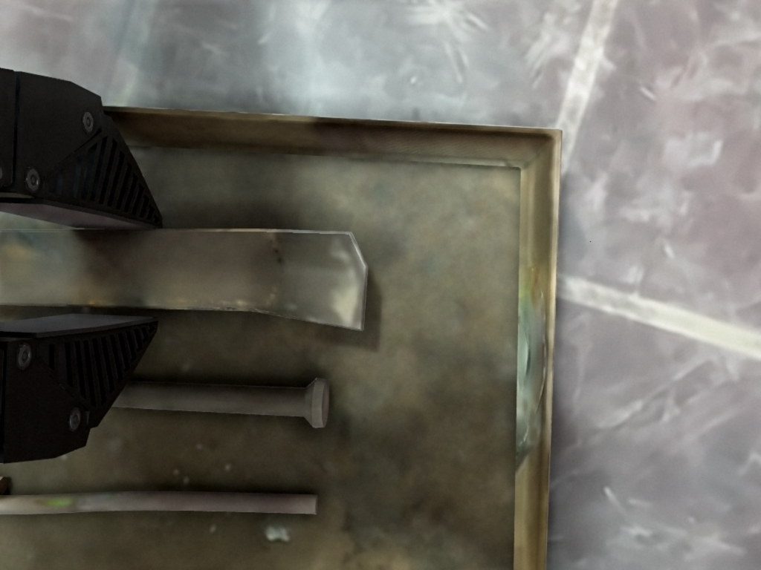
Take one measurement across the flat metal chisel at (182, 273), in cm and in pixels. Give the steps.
Actual size ≈ 2.4 cm
Edges: (180, 309), (185, 228)
Size in pixels = sqrt((185 - 180)^2 + (309 - 228)^2) = 81 px
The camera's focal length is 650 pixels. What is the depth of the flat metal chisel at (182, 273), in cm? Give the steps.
Depth = focal length * actual size / size in pixels = 650 * 2.4 / 81 = 19.3 cm
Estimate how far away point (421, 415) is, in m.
0.219
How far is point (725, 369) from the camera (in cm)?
22.1
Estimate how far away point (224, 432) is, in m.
0.221
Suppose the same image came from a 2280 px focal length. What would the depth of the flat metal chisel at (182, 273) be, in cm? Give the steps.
Depth = focal length * actual size / size in pixels = 2280 * 2.4 / 81 = 67.6 cm
